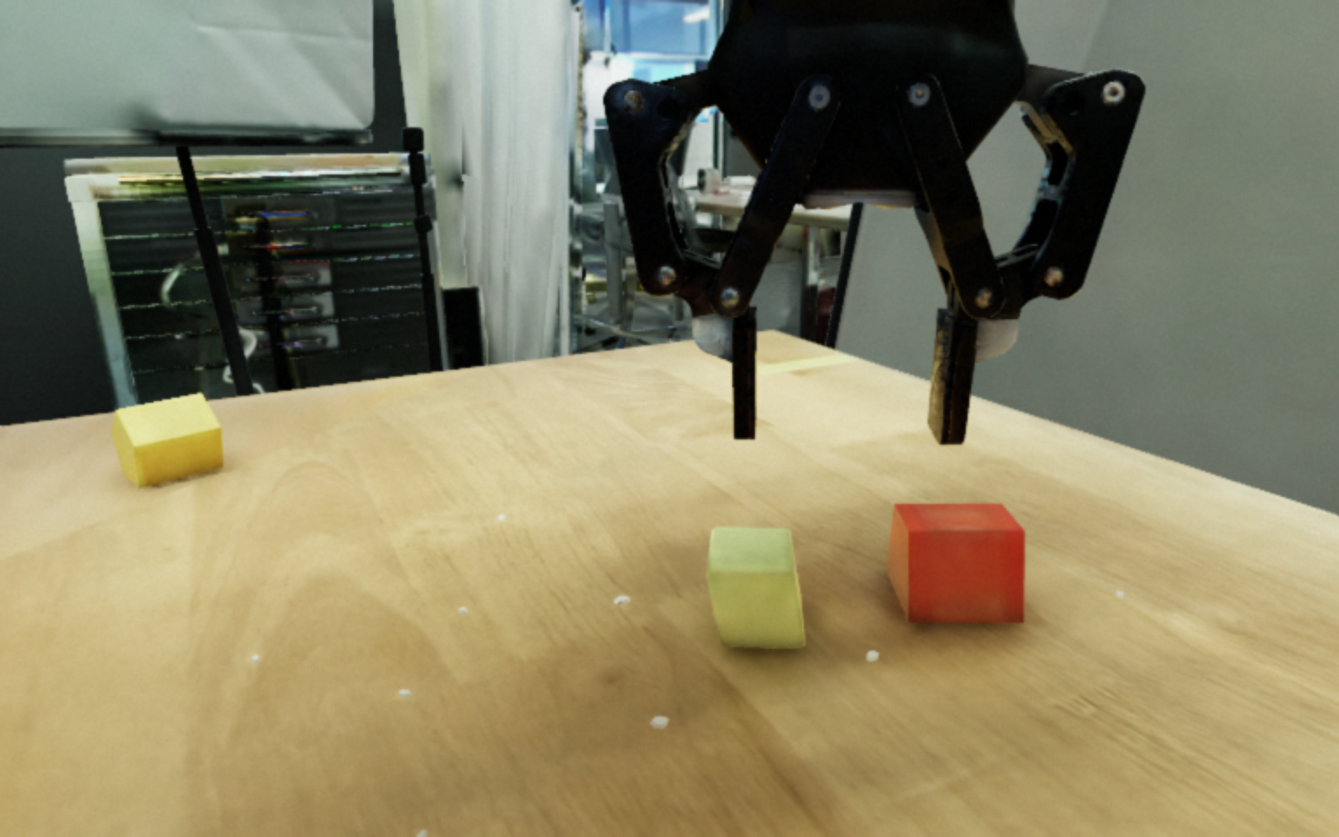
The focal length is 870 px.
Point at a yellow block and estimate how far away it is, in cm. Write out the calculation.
Location: (171, 426)
Edges: (116, 452), (220, 425)
Size in the image = √((220 - 116)² + (452 - 425)²) = 107 px
True size ≈ 5.2 cm
Distance from the camera = focal length · true size / size in the image = 870 · 5.2 / 107 = 42.3 cm
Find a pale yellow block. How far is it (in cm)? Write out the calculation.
Location: (748, 600)
Edges: (748, 528), (759, 646)
Size in the image = √((759 - 748)² + (646 - 528)²) = 119 px
True size ≈ 4.2 cm
Distance from the camera = focal length · true size / size in the image = 870 · 4.2 / 119 = 30.7 cm
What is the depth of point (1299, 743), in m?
0.24
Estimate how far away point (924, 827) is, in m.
0.21
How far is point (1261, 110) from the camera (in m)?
0.68
